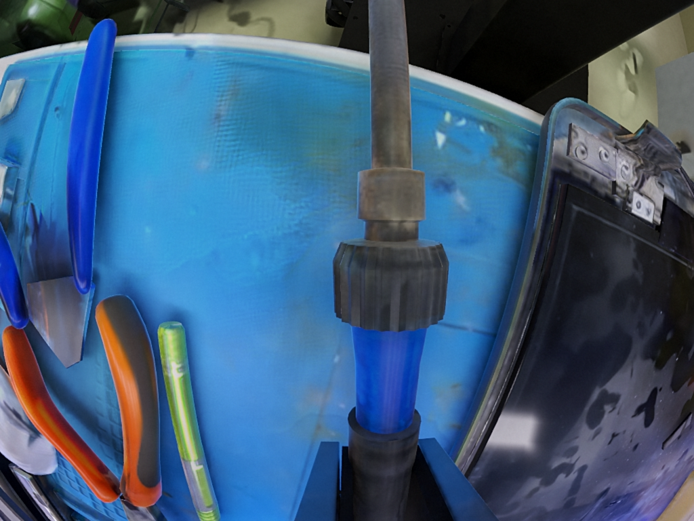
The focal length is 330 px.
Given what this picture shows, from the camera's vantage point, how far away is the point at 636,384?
8.4cm

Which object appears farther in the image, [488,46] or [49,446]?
[488,46]

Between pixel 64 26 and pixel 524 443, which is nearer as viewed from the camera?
pixel 524 443

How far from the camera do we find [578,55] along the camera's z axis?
26.9 centimetres

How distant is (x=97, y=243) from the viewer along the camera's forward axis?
0.085 m

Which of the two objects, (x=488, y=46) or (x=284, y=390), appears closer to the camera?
(x=284, y=390)

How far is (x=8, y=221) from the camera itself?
82mm

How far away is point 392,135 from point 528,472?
11.9 centimetres

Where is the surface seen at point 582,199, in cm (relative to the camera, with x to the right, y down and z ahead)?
(6.8, -1.8, 7.5)

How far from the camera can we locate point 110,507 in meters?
0.101

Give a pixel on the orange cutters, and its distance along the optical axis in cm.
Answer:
(141, 397), 7.7 cm

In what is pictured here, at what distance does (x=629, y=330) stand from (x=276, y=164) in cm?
12.6

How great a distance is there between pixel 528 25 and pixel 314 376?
406 mm

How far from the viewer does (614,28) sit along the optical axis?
0.629 ft

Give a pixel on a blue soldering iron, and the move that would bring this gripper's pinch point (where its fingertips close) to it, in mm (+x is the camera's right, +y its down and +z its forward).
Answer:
(373,281), offset (-3, -48, -19)

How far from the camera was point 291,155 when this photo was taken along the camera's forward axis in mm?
83

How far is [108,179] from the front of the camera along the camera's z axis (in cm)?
8.3

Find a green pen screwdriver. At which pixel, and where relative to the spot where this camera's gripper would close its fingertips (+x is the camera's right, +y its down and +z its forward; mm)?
[198,482], offset (-59, 27, 26)

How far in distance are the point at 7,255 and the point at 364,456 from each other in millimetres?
134

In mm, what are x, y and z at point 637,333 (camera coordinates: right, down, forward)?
(103, 26, 81)
